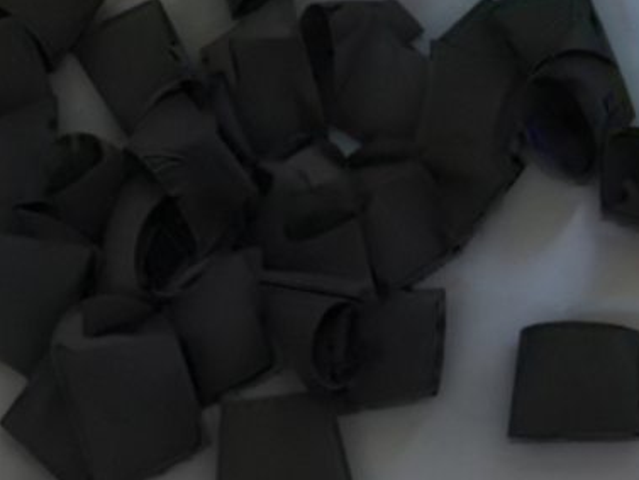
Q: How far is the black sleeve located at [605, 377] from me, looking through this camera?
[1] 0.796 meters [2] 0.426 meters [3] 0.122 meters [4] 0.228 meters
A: 1
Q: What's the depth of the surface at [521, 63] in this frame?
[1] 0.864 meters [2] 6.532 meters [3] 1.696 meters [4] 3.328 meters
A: 1
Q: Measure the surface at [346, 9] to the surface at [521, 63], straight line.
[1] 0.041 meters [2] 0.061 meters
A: 2
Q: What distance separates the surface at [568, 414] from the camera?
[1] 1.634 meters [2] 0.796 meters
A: 2
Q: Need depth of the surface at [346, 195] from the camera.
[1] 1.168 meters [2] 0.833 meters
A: 2
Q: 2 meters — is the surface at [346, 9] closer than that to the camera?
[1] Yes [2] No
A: 1
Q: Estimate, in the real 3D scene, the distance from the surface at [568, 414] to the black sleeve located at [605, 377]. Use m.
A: 0.016 meters
